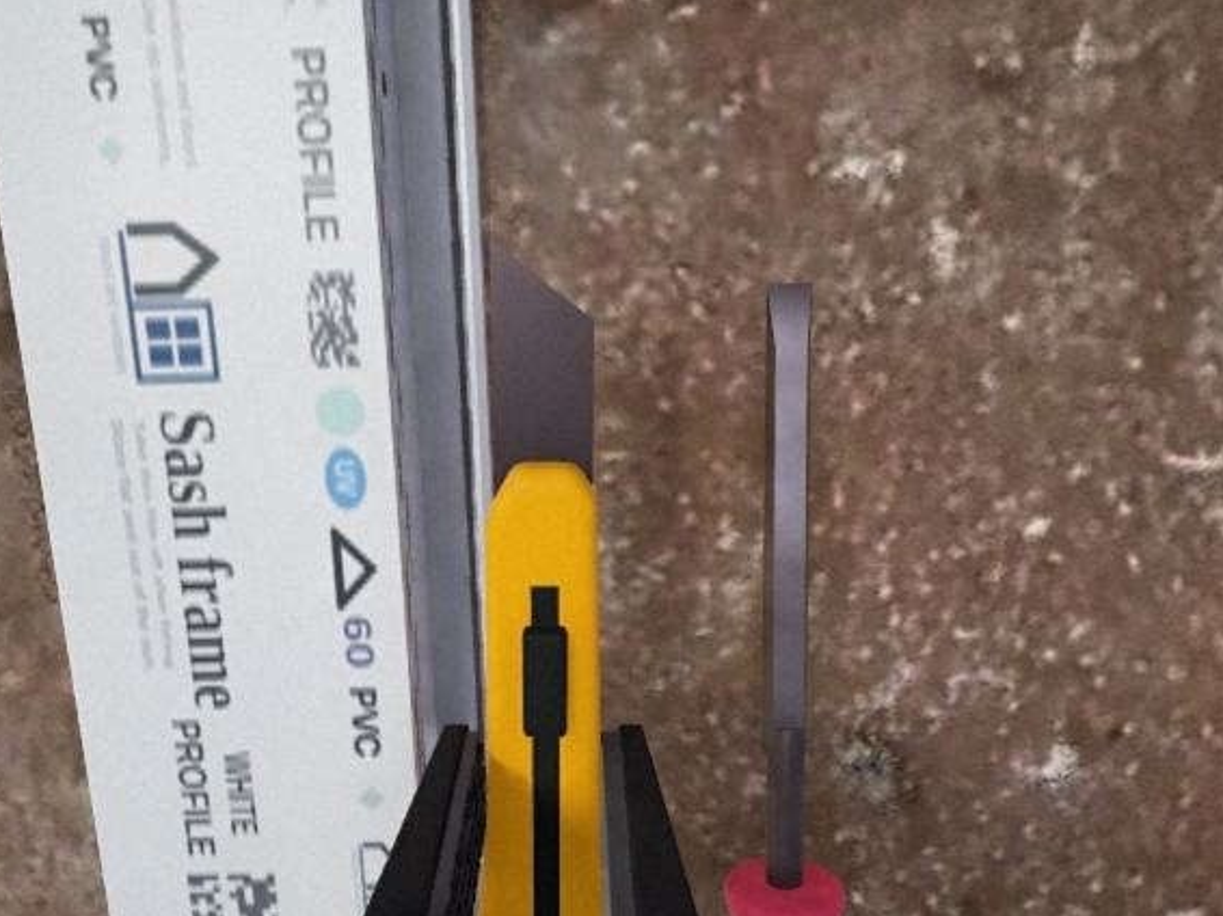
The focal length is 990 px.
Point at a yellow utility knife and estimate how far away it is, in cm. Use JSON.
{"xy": [532, 869], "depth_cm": 17.9}
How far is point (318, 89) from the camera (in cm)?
17.6
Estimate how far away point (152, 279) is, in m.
0.18
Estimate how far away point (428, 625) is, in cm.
23.3
